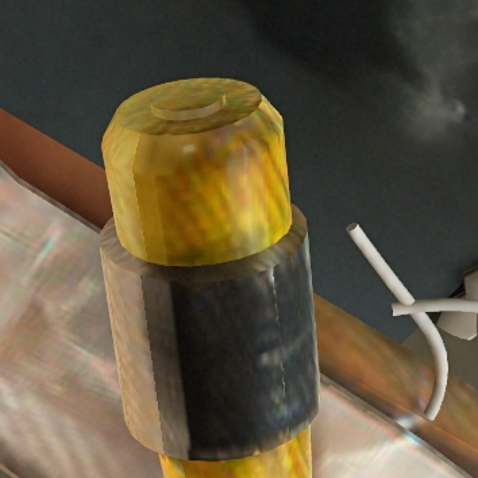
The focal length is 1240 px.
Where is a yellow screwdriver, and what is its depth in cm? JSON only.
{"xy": [220, 191], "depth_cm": 12.7}
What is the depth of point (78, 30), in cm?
44.5
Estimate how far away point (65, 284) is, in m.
0.155
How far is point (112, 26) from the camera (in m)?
0.444
